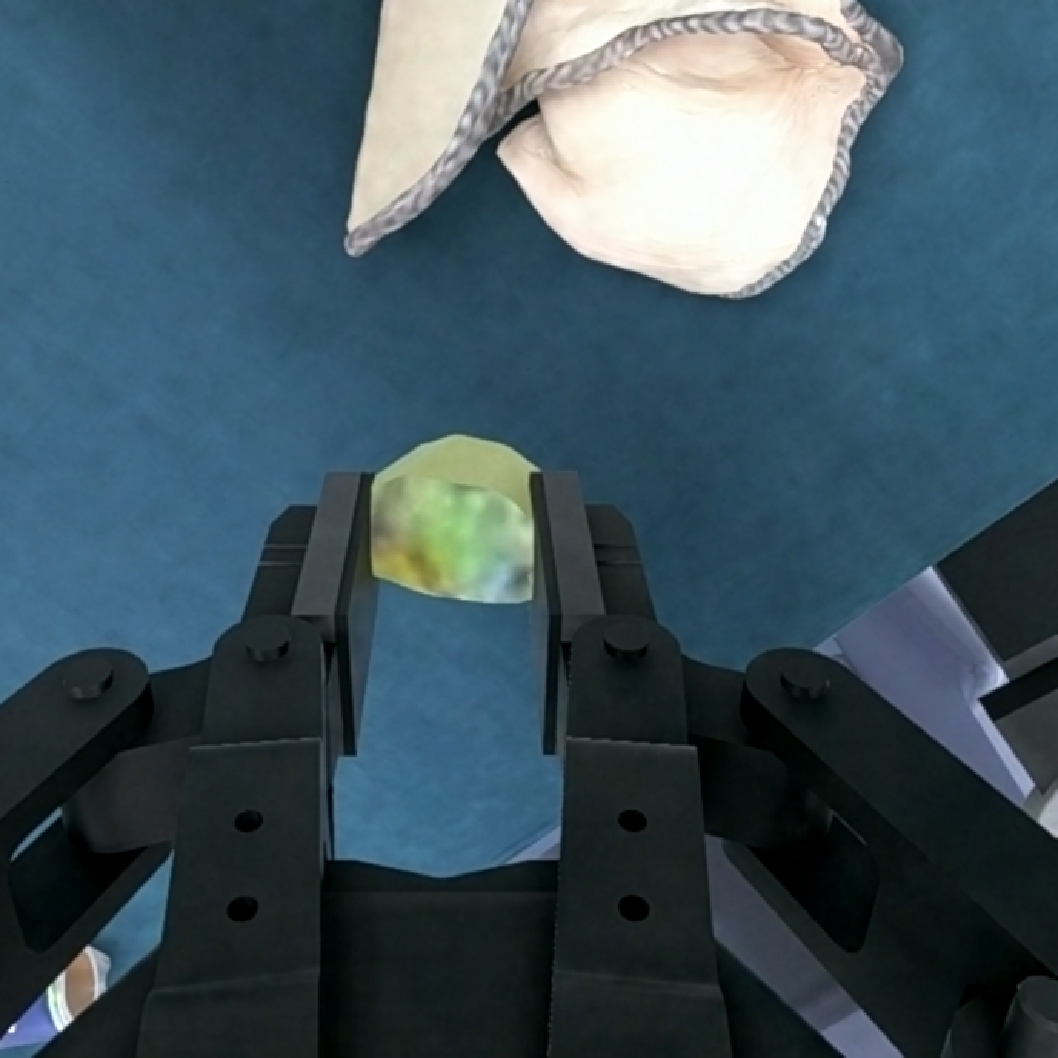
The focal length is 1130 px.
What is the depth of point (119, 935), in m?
0.48
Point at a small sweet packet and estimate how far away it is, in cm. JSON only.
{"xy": [428, 508], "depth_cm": 15.7}
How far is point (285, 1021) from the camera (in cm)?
7.7
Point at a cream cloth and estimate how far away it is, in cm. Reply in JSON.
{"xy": [658, 136], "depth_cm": 27.7}
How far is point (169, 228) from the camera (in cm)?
33.1
